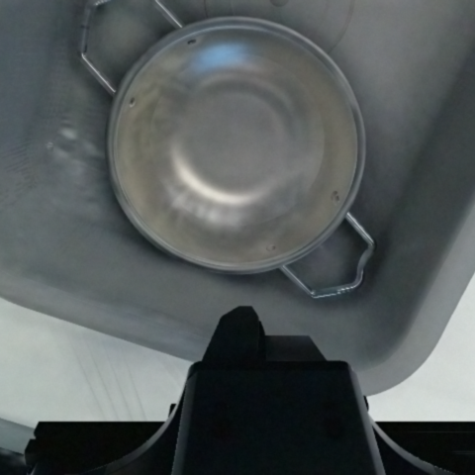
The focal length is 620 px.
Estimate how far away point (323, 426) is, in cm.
8.6
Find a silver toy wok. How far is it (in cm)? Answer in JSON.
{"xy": [249, 118], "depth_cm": 25.8}
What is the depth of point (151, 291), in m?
0.23
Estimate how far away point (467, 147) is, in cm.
21.2
